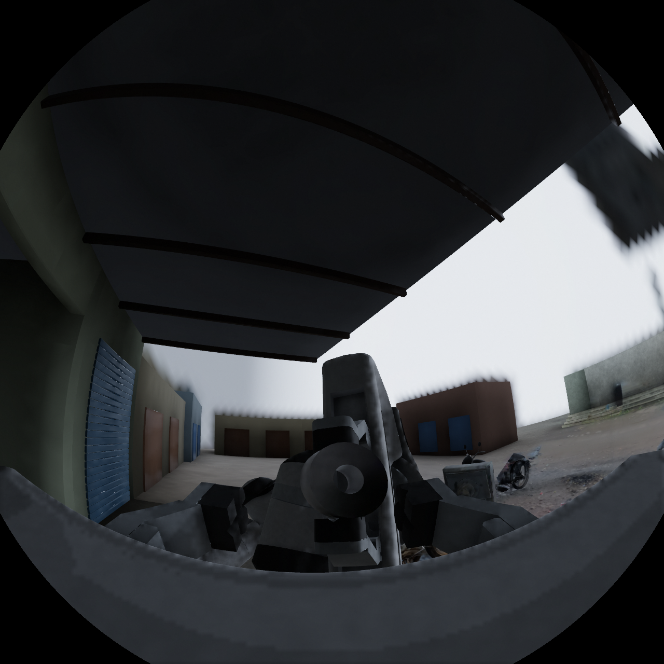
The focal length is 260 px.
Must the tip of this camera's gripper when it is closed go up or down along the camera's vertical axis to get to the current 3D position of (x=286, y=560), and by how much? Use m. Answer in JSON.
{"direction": "down", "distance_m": 0.169}

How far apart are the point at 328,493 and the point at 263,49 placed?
1583mm

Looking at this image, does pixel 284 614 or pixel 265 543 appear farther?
pixel 265 543

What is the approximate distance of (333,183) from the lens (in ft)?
5.177

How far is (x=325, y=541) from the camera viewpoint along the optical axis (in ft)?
0.237

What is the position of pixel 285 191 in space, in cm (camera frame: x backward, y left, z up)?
(-161.6, 32.7, 98.2)

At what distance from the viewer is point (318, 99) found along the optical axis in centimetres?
100.6

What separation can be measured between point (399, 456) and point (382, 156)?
1714mm

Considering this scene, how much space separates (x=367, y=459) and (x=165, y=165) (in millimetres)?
1976

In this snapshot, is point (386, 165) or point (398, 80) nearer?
point (398, 80)

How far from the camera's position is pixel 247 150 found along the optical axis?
1276 mm

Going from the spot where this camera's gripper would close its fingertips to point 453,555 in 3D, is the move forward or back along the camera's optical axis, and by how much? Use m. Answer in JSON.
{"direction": "back", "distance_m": 0.047}

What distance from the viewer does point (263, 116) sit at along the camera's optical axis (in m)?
1.073

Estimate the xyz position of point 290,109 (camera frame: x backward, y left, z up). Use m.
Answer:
(-0.981, 0.211, 1.141)

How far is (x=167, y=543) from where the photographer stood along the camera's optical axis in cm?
4.3

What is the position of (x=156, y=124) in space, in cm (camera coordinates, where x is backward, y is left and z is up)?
(-94.1, 104.2, 123.3)

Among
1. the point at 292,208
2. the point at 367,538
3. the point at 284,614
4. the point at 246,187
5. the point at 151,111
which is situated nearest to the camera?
the point at 284,614

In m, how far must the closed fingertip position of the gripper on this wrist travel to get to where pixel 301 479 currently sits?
0.015

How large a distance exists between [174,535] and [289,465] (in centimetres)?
24.3

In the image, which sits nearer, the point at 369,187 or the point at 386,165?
the point at 386,165

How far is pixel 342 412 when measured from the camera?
0.538 feet

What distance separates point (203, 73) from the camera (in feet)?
2.446

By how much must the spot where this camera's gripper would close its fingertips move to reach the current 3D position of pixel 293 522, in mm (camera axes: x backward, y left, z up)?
(-141, 36, -137)

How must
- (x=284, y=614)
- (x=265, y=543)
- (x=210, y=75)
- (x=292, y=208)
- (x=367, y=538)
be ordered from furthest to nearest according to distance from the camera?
(x=292, y=208) > (x=210, y=75) > (x=265, y=543) > (x=367, y=538) > (x=284, y=614)

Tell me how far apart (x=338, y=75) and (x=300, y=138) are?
45.9 centimetres

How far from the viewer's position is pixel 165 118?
3.042 feet

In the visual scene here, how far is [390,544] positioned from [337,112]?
1652mm
